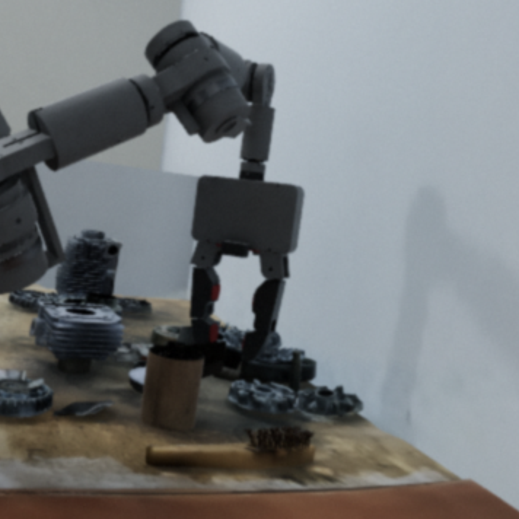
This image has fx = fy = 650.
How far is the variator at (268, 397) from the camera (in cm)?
99.0
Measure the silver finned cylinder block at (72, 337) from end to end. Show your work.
Physical size ≈ 15.9 cm
Endpoints: (29, 335), (119, 341)
Size in the image = √((119 − 29)² + (341 − 335)²) = 90 px
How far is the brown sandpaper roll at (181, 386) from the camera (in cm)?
91.9
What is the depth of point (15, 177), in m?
0.74
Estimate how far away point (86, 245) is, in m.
1.56
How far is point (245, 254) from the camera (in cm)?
106.6
